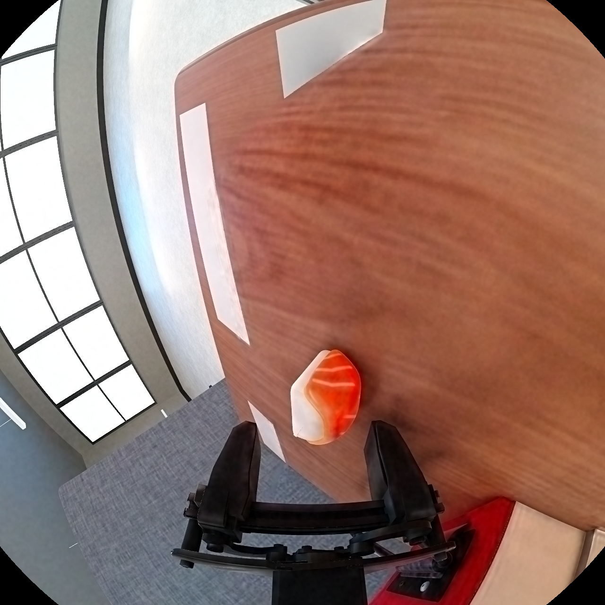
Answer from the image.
Prompt: Which one is deeper in the image, the spot at x=563, y=218 or the spot at x=448, y=367?
[1] the spot at x=563, y=218 [2] the spot at x=448, y=367
Response: [2] the spot at x=448, y=367

Prompt: Could you estimate how far the salmon sushi at x=321, y=413 is from the camera?
[1] 15.4 centimeters [2] 7.0 centimeters [3] 22.9 centimeters [4] 10.4 centimeters
Response: [4] 10.4 centimeters

Prompt: Does the spot at x=545, y=450 fall at a range of less than 4.4 centimeters from the camera?
[1] Yes [2] No
Response: [2] No

Prompt: Of the spot at x=168, y=436 and the spot at x=199, y=201, which one is farther from the camera?
[1] the spot at x=199, y=201 [2] the spot at x=168, y=436
Response: [2] the spot at x=168, y=436

Prompt: What is the depth value of the spot at x=241, y=384?
[1] 77.9 centimeters [2] 25.2 centimeters [3] 136.9 centimeters [4] 44.4 centimeters
Response: [2] 25.2 centimeters

